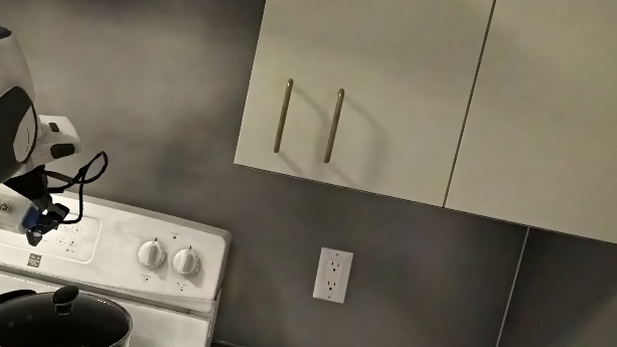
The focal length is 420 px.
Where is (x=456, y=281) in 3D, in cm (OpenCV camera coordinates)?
(30.0, 22.8, 95.7)

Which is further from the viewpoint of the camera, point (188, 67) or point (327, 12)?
point (188, 67)

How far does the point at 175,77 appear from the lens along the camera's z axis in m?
0.900

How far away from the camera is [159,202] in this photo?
0.920m

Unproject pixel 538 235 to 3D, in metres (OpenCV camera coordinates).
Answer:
(0.442, 0.122, 0.915)

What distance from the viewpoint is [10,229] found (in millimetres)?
449

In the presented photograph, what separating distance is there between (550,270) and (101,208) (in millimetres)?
879

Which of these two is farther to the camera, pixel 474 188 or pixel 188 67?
pixel 188 67

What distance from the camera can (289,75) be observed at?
0.596 metres

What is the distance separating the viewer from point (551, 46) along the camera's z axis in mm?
612

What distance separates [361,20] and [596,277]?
55.3cm

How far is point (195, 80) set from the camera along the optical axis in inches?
35.53

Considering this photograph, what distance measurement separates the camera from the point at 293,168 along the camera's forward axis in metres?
0.607

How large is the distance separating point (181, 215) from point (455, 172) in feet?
1.918

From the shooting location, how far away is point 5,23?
2.873 feet

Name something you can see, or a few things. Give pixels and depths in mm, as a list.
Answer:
- cookware (97,329): 636 mm

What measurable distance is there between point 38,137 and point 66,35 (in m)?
0.518
